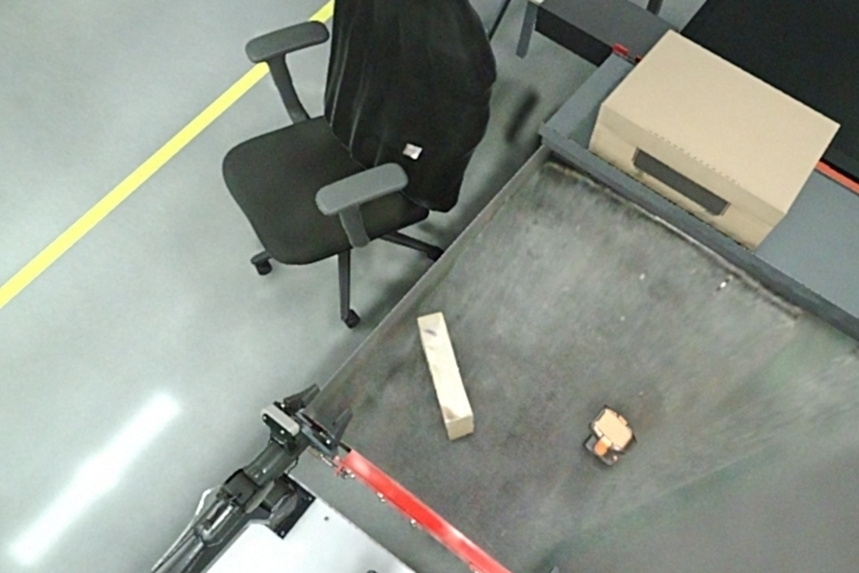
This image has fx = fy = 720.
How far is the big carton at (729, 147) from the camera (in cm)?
164.0
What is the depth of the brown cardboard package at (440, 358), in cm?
154.4
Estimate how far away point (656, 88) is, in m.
1.710
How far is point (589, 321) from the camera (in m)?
1.686
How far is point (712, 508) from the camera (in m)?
1.523
